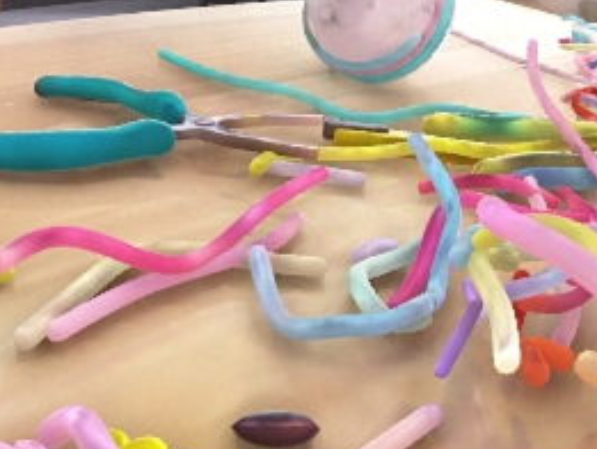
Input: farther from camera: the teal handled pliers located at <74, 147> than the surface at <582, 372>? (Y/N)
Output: Y.
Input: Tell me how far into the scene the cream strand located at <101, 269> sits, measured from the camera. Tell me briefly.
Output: Estimated at 9 inches.
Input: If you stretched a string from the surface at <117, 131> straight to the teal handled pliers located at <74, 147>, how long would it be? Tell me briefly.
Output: Estimated: 1 inch.
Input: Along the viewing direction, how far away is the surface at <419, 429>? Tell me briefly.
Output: Roughly 7 inches from the viewpoint.
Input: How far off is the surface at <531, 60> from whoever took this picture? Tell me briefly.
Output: I'd say 16 inches.
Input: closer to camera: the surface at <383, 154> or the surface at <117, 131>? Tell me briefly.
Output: The surface at <117, 131> is closer.
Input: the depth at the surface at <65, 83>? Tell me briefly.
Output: Close to 14 inches.
